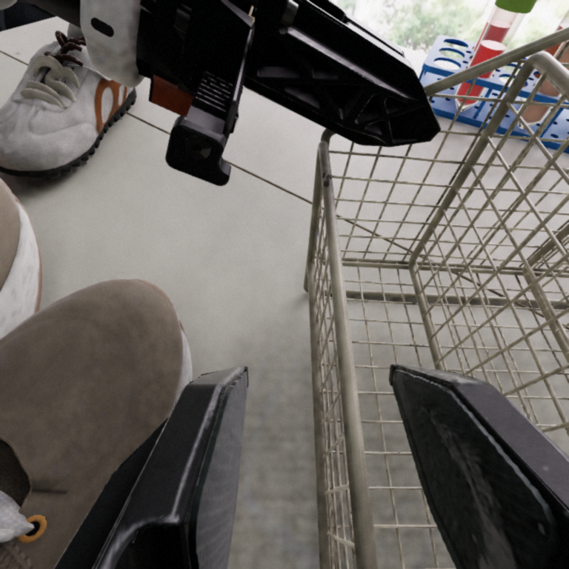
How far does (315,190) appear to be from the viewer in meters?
0.15

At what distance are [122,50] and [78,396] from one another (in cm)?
11.0

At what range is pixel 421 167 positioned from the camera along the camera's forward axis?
0.33 metres

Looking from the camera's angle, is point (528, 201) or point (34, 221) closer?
point (528, 201)

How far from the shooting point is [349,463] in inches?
2.58

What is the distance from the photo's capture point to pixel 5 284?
0.18 meters

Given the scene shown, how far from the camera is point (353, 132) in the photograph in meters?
0.12

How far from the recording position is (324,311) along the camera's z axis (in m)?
0.14

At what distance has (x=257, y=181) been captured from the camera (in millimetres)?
294

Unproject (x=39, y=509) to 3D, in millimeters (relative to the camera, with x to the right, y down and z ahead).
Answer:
(-76, 69, 100)

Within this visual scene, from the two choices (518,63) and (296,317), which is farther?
(296,317)

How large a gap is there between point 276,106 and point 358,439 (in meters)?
0.39

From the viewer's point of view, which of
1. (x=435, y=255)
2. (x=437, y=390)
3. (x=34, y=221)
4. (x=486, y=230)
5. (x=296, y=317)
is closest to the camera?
(x=437, y=390)

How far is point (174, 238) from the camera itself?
0.816 feet

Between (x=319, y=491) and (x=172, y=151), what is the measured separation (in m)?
0.13

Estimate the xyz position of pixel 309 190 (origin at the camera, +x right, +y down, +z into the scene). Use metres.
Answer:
(0.022, -0.084, 0.292)

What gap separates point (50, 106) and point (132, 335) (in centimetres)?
24.7
